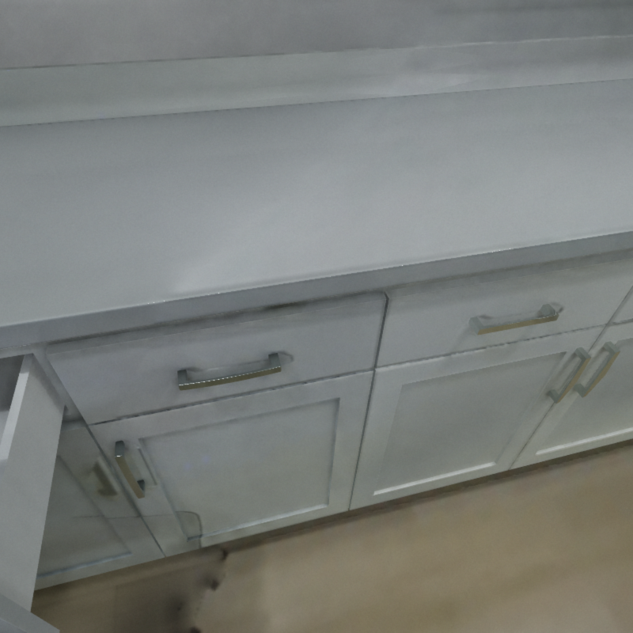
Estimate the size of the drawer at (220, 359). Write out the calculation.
Actual span ≈ 47.0 cm
Endpoints: (64, 385), (379, 334)
Apparent span = sqrt((379 - 64)^2 + (385 - 334)^2) = 319 px
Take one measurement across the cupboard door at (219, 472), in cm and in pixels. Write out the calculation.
Actual span ≈ 46.2 cm
Endpoints: (127, 490), (359, 445)
Apparent span = sqrt((359 - 127)^2 + (490 - 445)^2) = 236 px
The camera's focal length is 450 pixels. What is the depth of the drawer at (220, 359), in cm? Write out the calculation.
Distance from the camera = focal length * actual span / apparent span = 450 * 47.0 / 319 = 66.3 cm
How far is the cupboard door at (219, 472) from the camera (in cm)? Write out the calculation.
Distance from the camera = focal length * actual span / apparent span = 450 * 46.2 / 236 = 88.1 cm
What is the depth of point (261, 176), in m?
0.782
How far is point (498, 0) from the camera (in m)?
1.013
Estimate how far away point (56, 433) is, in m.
0.649
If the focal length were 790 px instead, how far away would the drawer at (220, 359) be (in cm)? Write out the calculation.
Distance from the camera = focal length * actual span / apparent span = 790 * 47.0 / 319 = 116.4 cm
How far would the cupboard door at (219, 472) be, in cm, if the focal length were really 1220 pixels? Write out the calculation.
Distance from the camera = focal length * actual span / apparent span = 1220 * 46.2 / 236 = 238.8 cm
